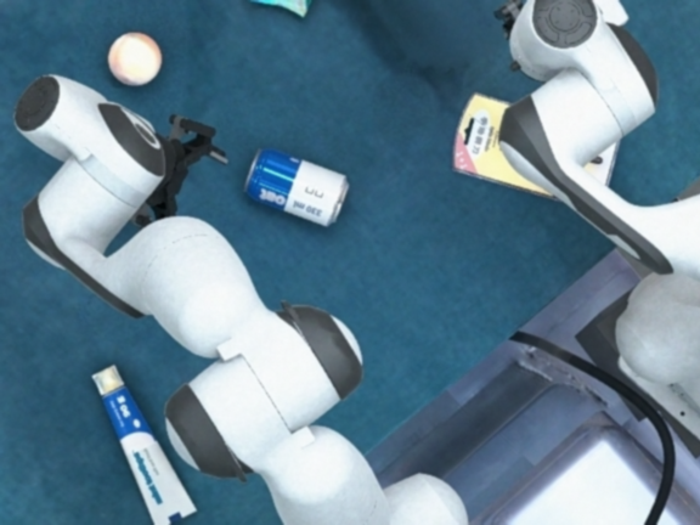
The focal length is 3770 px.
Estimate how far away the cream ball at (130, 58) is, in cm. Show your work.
Actual size ≈ 6.4 cm
Endpoints: (108, 58), (161, 58)
Apparent size = 161 − 108 = 53 px
Depth = focal length × actual size / apparent size = 3770 × 6.4 / 53 = 455.2 cm
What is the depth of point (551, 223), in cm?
460.6
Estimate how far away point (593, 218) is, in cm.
398.8
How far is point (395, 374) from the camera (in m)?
4.573
